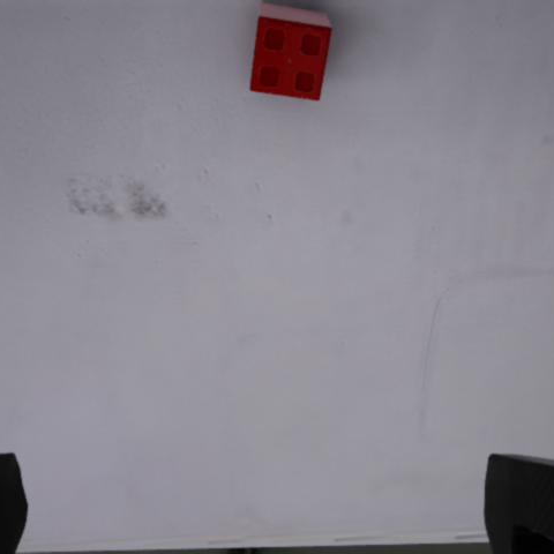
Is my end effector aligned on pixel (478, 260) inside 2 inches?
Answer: no
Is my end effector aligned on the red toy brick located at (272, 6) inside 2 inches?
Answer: no
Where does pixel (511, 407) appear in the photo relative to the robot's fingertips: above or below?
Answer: In the photo, pixel (511, 407) is above the robot's fingertips.
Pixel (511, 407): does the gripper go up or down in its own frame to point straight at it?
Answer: For pointing at pixel (511, 407), the required vertical shift in the gripper frame is down.
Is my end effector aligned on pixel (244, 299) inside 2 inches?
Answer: yes
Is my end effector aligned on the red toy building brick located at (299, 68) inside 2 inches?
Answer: no
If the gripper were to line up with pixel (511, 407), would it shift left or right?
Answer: Relative to the gripper, pixel (511, 407) is on the right.
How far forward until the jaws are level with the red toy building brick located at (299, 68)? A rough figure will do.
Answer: The along-axis distance from the fingertips to the red toy building brick located at (299, 68) works out to 18 centimetres.
